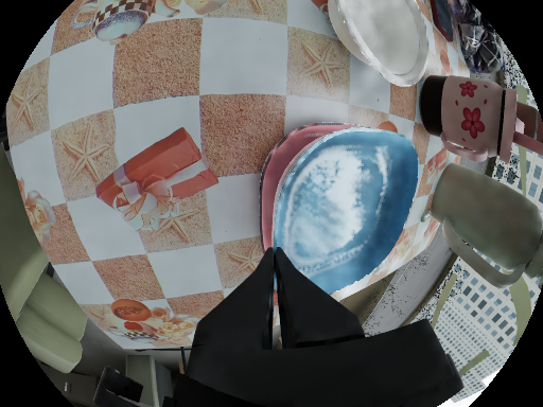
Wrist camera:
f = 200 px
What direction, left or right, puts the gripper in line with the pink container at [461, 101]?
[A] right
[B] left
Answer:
A
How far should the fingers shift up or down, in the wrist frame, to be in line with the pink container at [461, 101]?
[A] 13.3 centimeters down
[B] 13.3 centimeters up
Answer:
B
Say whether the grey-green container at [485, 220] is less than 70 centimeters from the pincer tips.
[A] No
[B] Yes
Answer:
B
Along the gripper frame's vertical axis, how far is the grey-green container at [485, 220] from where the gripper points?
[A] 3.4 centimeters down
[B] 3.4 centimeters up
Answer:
A
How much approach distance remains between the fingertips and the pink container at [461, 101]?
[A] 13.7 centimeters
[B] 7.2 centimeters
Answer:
B
